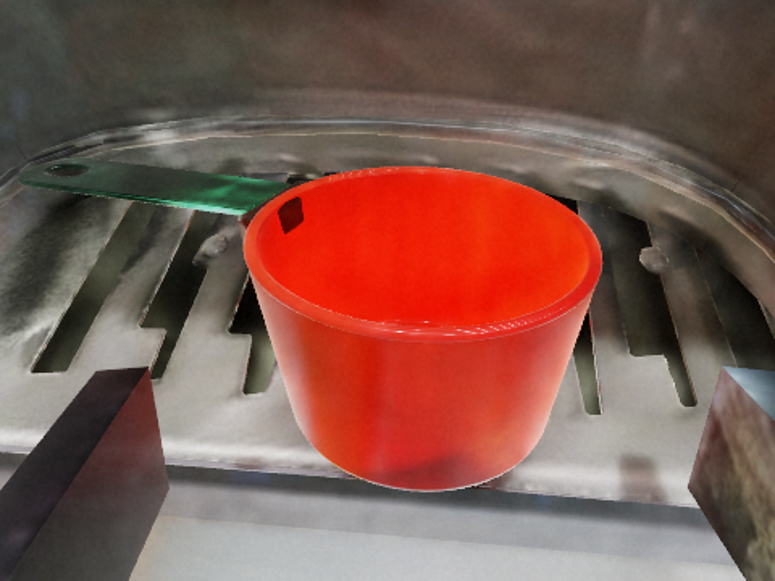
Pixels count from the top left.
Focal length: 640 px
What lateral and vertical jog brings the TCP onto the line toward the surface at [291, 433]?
Left by 2.6 centimeters and down by 3.2 centimeters.
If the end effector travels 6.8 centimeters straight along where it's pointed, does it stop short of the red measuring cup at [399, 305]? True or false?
False.
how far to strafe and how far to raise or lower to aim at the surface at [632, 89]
Right by 4.9 centimeters and up by 3.3 centimeters.
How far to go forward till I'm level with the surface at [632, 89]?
7.0 centimeters.
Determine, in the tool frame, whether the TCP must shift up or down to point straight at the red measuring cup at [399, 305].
Down.
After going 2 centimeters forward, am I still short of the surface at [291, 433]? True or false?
True.
